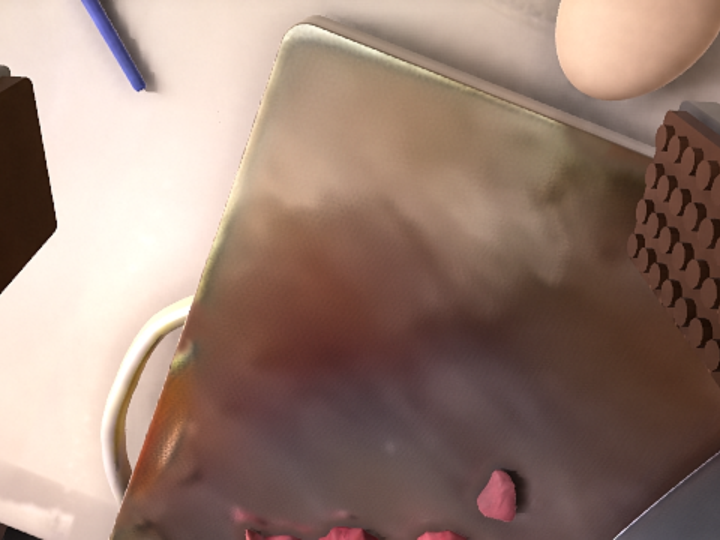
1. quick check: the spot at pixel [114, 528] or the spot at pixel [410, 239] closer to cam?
The spot at pixel [410, 239].
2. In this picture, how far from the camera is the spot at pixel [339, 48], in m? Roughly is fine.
0.22 m.
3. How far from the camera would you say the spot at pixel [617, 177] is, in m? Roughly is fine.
0.23 m.
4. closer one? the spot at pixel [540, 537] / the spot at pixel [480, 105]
The spot at pixel [480, 105].
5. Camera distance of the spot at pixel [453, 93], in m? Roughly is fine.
0.22 m.
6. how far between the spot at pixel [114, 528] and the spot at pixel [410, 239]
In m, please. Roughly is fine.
0.18 m.
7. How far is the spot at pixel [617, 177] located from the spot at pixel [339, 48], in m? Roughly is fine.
0.10 m.
